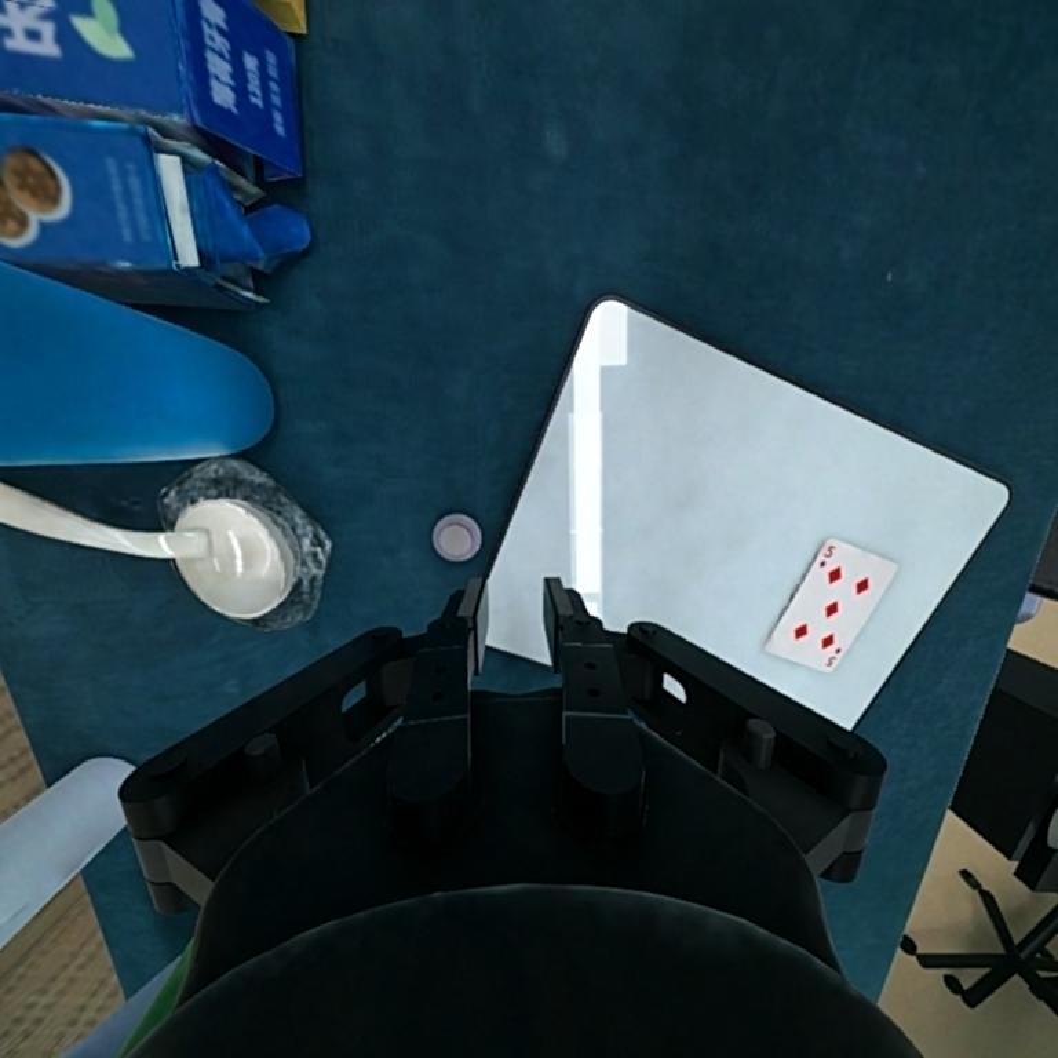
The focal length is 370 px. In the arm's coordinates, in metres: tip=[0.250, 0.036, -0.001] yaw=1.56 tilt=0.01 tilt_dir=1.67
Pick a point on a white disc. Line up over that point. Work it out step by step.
White disc: pixel (463, 544)
Spot straight below the gripper: (514, 545)
Offset right in the image ~ -0.031 m
Offset up in the image ~ 0.003 m
Image right, in the arm's axes = (cos(yaw), sin(yaw)) = (cos(1.56), sin(1.56)) = (0.011, 1.000)
Image up, in the arm's axes = (-sin(yaw), cos(yaw)) = (-1.000, 0.011)
Move = offset right * image right + offset up * image up = -0.031 * (0.011, 1.000) + 0.003 * (-1.000, 0.011) = (-0.003, -0.031) m
New position = tip + move = (0.250, 0.036) + (-0.003, -0.031) = (0.247, 0.005) m
Length of the move = sqrt((-0.003)**2 + (-0.031)**2) = 0.031 m
Lined up before moving (within 0.02 m)? 0.031 >= 0.02, so no
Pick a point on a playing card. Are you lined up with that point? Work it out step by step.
Playing card: pixel (825, 621)
Spot straight below the gripper: (514, 545)
Offset right in the image ~ 0.213 m
Offset up in the image ~ -0.056 m
Image right, in the arm's axes = (cos(yaw), sin(yaw)) = (cos(1.56), sin(1.56)) = (0.011, 1.000)
Image up, in the arm's axes = (-sin(yaw), cos(yaw)) = (-1.000, 0.011)
Move = offset right * image right + offset up * image up = 0.213 * (0.011, 1.000) + (-0.056) * (-1.000, 0.011) = (0.058, 0.212) m
New position = tip + move = (0.250, 0.036) + (0.058, 0.212) = (0.308, 0.248) m
Length of the move = sqrt(0.058**2 + 0.212**2) = 0.220 m
Lined up (within 0.02 m)? 0.220 >= 0.02, so no
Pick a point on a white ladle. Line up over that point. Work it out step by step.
White ladle: pixel (251, 580)
Spot straight below the gripper: (514, 545)
Offset right in the image ~ -0.163 m
Offset up in the image ~ -0.020 m
Image right, in the arm's axes = (cos(yaw), sin(yaw)) = (cos(1.56), sin(1.56)) = (0.011, 1.000)
Image up, in the arm's axes = (-sin(yaw), cos(yaw)) = (-1.000, 0.011)
Move = offset right * image right + offset up * image up = -0.163 * (0.011, 1.000) + (-0.020) * (-1.000, 0.011) = (0.018, -0.163) m
New position = tip + move = (0.250, 0.036) + (0.018, -0.163) = (0.268, -0.127) m
Length of the move = sqrt(0.018**2 + (-0.163)**2) = 0.164 m
Lined up before moving (within 0.02 m)? 0.164 >= 0.02, so no
